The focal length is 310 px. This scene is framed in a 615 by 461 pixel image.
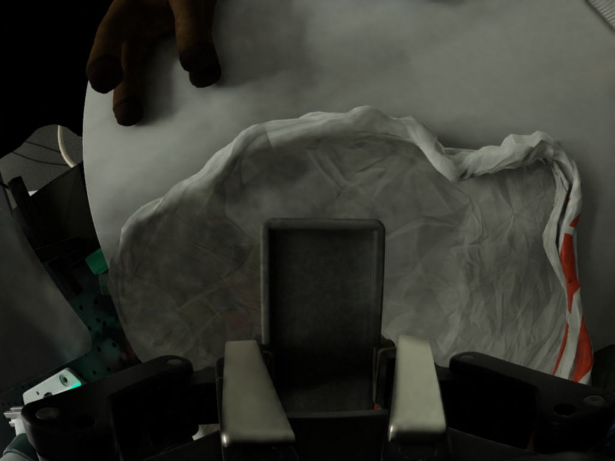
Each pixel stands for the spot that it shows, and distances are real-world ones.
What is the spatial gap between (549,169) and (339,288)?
0.258 metres

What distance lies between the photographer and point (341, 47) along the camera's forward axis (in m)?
0.240

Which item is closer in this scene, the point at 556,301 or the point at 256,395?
the point at 256,395

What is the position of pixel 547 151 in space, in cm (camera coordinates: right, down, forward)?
(19.3, -6.4, 19.3)

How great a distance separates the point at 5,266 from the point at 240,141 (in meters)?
0.201

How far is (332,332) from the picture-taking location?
0.394ft

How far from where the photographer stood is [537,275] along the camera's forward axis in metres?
0.251

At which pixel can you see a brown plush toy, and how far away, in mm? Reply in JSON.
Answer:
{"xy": [191, 26], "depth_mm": 182}

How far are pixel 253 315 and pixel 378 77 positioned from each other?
0.228m

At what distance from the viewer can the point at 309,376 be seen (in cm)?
12.1

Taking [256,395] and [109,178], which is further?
[109,178]

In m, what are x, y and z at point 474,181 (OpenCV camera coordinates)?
(0.147, -0.043, 0.246)

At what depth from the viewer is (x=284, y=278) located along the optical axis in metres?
0.120

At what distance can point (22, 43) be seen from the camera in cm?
35.6

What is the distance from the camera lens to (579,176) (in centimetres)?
19.7

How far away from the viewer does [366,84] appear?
24.2cm

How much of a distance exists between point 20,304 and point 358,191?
274 millimetres

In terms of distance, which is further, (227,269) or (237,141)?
(227,269)
